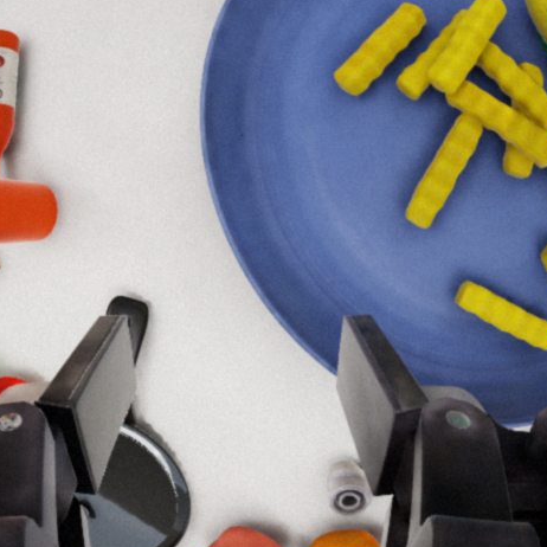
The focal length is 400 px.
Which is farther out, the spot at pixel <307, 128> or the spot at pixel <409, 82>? The spot at pixel <307, 128>.
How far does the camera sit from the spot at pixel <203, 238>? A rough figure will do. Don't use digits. Nineteen centimetres.
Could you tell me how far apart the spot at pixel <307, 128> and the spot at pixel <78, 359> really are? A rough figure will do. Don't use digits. Fourteen centimetres.
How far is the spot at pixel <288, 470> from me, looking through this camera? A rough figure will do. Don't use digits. Twenty centimetres.
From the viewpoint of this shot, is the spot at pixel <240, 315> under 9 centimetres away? No.
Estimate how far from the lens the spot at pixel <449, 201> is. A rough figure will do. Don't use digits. Sixteen centimetres.
